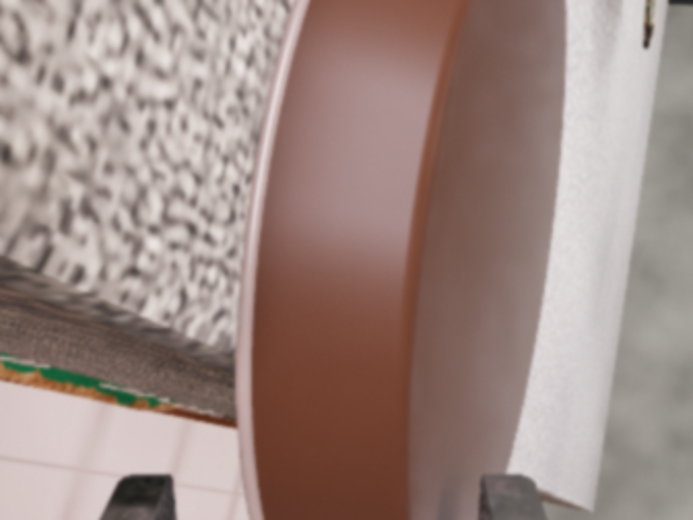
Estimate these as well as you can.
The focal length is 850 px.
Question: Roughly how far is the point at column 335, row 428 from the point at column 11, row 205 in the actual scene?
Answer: 0.058 meters

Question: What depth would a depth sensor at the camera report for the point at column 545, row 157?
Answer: 0.206 meters

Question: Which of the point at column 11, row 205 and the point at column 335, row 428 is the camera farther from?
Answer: The point at column 335, row 428

